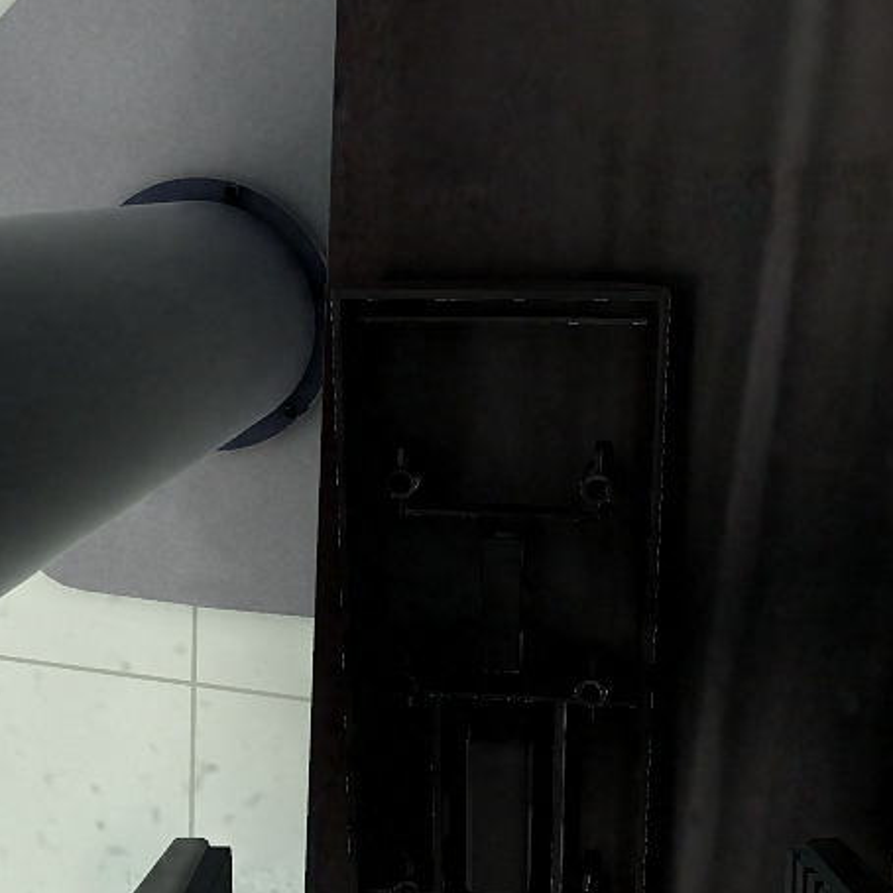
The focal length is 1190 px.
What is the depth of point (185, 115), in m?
0.906
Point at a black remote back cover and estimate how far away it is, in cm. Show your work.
Pixel: (508, 882)
Endpoints: (344, 706), (651, 706)
Size in the image = 651 - 344 = 307 px
Real size ≈ 4.4 cm
Depth = focal length * real size / size in the image = 1190 * 4.4 / 307 = 17.1 cm
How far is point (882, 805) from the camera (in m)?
0.182
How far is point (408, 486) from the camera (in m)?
0.169
